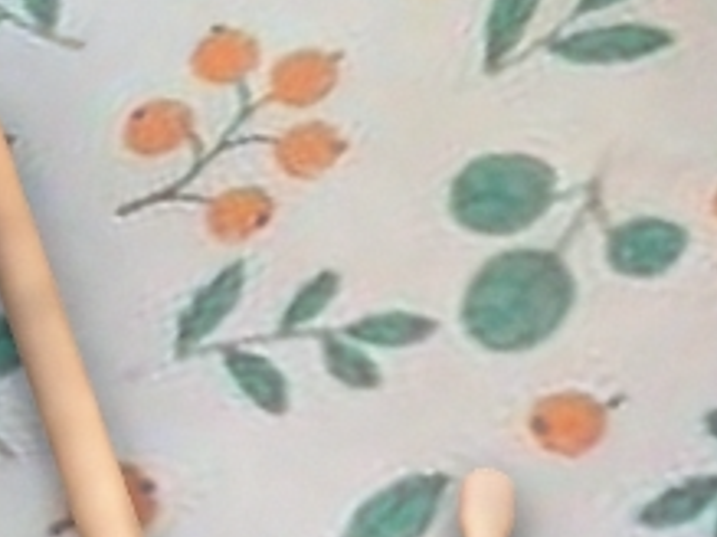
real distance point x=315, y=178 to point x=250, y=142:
25 millimeters.
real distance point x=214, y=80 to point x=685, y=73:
141 millimeters.
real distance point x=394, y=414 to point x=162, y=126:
129 millimeters.
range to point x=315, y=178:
938 millimeters.
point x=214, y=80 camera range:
965 millimeters.
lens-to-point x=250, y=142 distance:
949 millimeters.
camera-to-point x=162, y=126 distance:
957 millimeters.
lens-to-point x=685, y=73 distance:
944 millimeters.
